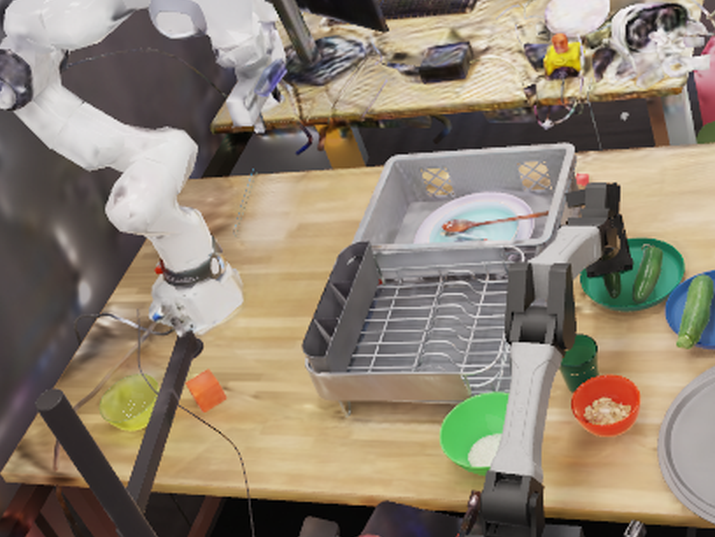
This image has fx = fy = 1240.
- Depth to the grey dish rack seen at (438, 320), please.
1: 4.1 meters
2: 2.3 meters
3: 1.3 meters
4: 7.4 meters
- 2
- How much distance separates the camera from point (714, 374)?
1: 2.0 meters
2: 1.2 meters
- 1
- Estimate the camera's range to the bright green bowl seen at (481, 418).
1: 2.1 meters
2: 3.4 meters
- 1
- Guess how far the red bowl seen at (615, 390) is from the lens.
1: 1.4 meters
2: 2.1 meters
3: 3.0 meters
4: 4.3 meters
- 2
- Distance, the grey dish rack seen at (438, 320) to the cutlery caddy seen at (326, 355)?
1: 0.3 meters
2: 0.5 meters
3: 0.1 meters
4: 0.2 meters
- 1
